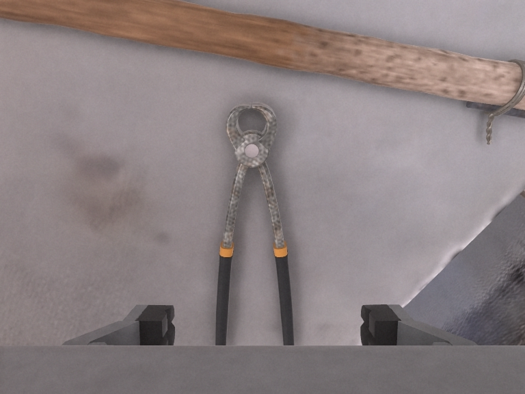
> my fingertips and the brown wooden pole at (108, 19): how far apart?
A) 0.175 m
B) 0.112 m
A
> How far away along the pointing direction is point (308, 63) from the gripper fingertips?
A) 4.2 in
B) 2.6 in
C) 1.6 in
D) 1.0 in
B
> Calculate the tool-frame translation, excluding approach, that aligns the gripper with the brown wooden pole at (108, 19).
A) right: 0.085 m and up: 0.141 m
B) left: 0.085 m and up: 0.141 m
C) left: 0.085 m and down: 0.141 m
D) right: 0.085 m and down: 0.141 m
B
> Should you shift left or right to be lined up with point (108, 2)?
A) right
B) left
B
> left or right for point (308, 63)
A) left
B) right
B
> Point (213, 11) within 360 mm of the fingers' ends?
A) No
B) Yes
B
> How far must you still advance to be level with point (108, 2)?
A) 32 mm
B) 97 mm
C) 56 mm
C
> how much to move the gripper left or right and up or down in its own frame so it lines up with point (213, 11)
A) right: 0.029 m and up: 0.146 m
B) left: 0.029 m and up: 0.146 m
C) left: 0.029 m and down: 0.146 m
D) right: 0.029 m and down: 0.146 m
B
